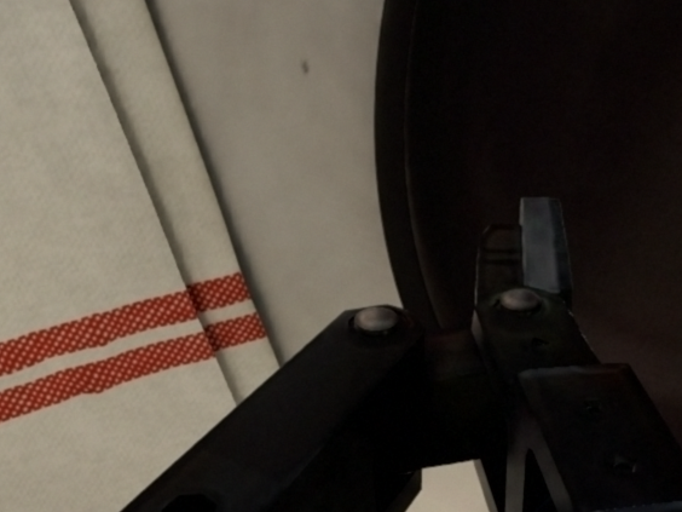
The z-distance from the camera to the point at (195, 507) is 9.4 centimetres.
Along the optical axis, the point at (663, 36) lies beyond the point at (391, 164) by 6.1 centimetres.
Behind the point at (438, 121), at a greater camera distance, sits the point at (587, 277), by 4.1 centimetres.
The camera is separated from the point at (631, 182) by 29.3 centimetres.
